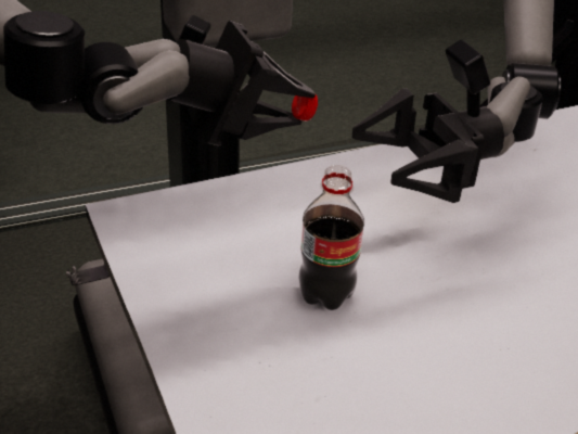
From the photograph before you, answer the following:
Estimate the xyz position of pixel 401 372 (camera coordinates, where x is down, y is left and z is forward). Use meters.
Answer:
(0.152, -0.110, 0.802)

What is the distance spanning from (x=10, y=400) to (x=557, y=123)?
1.127 meters

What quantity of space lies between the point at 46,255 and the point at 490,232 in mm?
1258

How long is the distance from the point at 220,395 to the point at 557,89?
52.9 cm

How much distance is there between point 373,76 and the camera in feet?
8.988

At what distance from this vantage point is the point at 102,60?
0.703m

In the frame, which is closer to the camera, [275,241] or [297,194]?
[275,241]

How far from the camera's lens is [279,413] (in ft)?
2.479

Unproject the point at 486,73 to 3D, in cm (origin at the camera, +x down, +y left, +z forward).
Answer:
(-14.6, -20.0, 83.3)

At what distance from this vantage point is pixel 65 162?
7.398ft

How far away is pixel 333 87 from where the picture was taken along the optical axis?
2666 mm

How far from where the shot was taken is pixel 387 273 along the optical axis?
918mm

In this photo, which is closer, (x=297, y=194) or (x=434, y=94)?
(x=434, y=94)

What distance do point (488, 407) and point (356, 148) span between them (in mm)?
1614

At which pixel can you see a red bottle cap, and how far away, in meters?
(302, 113), 0.816 meters

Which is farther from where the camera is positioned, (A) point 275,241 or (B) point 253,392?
(A) point 275,241

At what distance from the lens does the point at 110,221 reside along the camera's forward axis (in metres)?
0.969

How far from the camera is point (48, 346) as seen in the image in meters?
1.716
